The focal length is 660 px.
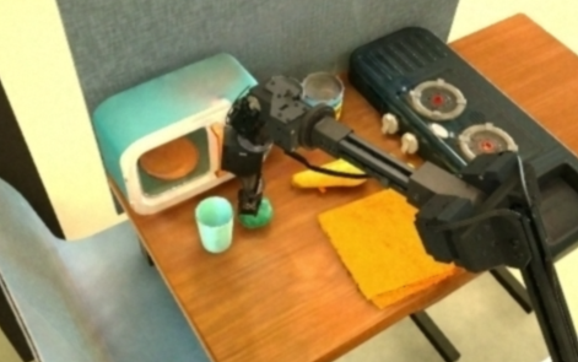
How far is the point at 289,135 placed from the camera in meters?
0.645

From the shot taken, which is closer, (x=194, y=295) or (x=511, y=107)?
(x=194, y=295)

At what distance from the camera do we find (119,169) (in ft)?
2.776

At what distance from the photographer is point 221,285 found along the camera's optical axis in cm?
86.5

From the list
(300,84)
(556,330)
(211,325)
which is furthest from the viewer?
(300,84)

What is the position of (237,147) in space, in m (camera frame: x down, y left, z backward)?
(-0.038, 0.058, -0.745)

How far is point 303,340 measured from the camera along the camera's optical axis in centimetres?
82.1

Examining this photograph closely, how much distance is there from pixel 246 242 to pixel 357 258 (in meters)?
0.155

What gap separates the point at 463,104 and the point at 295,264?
376mm

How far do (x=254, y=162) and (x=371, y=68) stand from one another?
0.391 m

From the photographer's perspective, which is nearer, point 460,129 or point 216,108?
point 216,108

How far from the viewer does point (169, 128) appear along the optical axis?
825 millimetres

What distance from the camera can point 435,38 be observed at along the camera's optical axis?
1130 millimetres

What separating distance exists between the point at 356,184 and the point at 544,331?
0.429m

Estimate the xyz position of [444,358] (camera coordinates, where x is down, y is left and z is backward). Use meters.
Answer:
(0.417, -0.365, -1.536)

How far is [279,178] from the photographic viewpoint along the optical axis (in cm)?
98.0

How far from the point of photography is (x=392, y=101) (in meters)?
1.031
